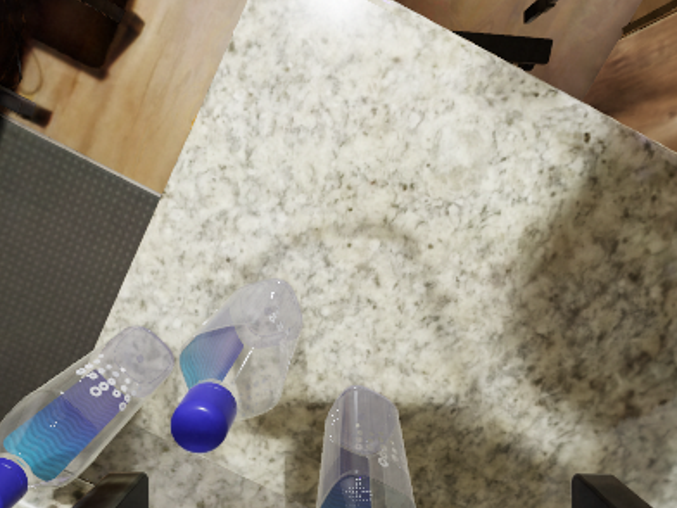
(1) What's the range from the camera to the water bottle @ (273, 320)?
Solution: Approx. 285 mm
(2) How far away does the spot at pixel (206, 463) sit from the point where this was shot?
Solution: Approx. 416 mm
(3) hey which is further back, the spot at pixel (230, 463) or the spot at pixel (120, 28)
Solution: The spot at pixel (120, 28)
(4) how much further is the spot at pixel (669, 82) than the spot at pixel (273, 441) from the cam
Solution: Approx. 314 mm
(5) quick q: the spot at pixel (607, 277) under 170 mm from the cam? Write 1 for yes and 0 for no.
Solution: 0
